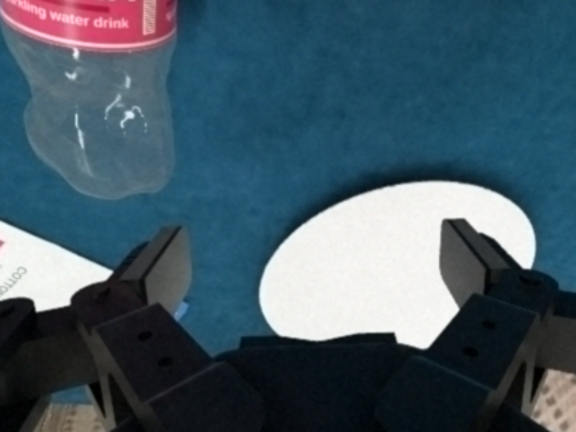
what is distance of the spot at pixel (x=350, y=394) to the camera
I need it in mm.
Around 75 mm.
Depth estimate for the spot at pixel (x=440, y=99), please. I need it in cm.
Around 23.6 cm.
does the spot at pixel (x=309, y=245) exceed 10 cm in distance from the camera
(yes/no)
Yes.
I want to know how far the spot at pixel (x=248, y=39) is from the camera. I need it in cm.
Around 20.5 cm.
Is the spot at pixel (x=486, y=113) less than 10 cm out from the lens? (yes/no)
No.
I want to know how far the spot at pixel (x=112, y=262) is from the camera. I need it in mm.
Around 317 mm.
